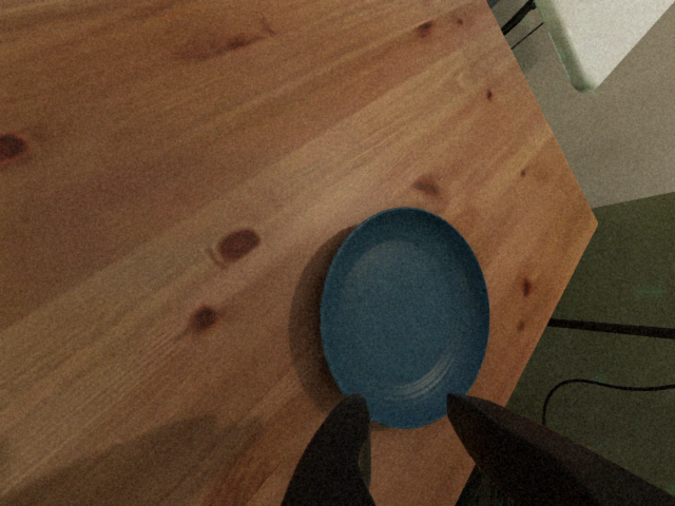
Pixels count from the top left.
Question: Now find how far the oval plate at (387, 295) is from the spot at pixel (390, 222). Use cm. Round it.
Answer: roughly 7 cm

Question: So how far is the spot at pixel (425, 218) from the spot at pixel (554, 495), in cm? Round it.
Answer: roughly 22 cm

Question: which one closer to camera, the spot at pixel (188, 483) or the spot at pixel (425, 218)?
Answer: the spot at pixel (188, 483)

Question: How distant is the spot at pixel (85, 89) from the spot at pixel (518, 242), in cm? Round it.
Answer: roughly 47 cm

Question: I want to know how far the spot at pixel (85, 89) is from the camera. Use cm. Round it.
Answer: roughly 18 cm

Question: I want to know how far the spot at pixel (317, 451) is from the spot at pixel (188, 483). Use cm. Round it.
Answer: roughly 17 cm

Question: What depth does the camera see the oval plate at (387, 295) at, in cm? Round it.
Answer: roughly 26 cm

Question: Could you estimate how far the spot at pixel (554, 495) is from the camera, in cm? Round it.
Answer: roughly 7 cm

